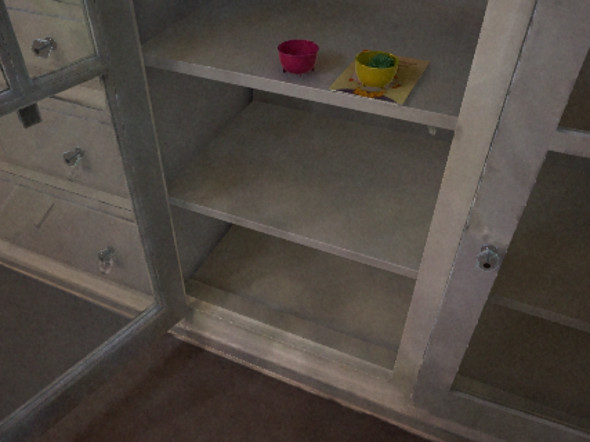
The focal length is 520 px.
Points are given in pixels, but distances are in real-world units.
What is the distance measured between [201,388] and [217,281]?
24.6 centimetres

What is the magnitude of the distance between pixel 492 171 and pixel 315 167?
47.2 centimetres

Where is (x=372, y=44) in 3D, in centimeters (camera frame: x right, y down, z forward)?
(12.3, -28.1, 82.6)

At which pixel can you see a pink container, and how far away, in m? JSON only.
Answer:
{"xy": [293, 51], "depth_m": 0.763}

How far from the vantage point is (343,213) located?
37.47 inches

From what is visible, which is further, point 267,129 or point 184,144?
point 267,129

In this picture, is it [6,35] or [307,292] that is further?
[307,292]

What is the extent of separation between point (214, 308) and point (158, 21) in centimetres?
60.5

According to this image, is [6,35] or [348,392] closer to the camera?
[6,35]

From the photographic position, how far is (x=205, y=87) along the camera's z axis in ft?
3.416

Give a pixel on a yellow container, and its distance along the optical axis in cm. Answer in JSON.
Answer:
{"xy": [373, 79], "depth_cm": 69.0}

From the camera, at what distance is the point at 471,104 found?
0.613 meters

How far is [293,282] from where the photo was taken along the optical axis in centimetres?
121.4

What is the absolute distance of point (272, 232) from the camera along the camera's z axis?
928mm

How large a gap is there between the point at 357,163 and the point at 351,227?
198 millimetres

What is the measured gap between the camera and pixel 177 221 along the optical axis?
3.560 ft

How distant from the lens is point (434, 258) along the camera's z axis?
2.555 ft

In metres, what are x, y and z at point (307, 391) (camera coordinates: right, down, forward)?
(0.026, 0.366, 1.107)

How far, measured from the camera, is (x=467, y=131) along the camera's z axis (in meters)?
0.636

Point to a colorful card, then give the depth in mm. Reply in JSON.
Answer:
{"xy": [404, 80], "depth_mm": 726}
